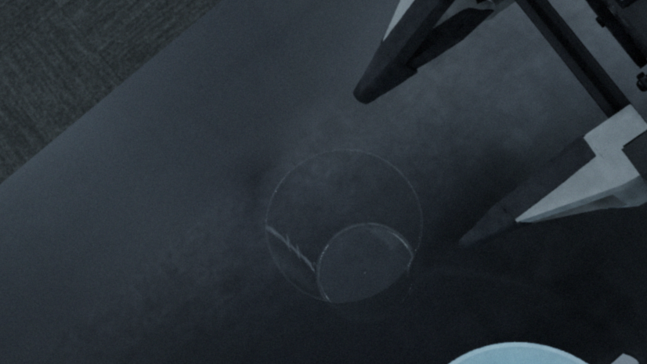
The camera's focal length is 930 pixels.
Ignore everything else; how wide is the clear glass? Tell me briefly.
To fit around the clear glass, the fingers should spread 8.4 cm.
